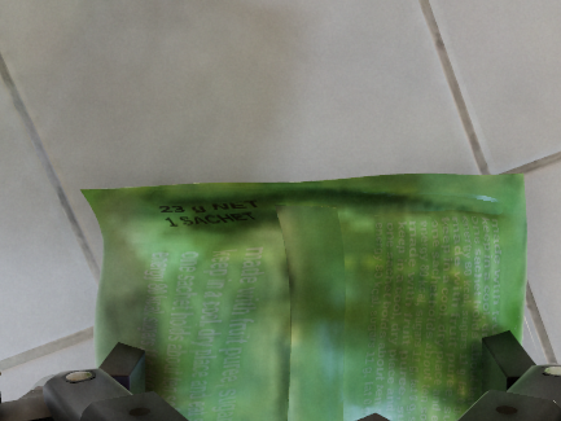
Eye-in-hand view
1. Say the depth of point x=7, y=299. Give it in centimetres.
Approx. 24.5 centimeters
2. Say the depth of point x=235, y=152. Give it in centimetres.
Approx. 23.1 centimeters
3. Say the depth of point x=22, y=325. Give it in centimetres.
Approx. 24.7 centimeters
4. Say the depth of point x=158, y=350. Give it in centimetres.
Approx. 16.9 centimeters
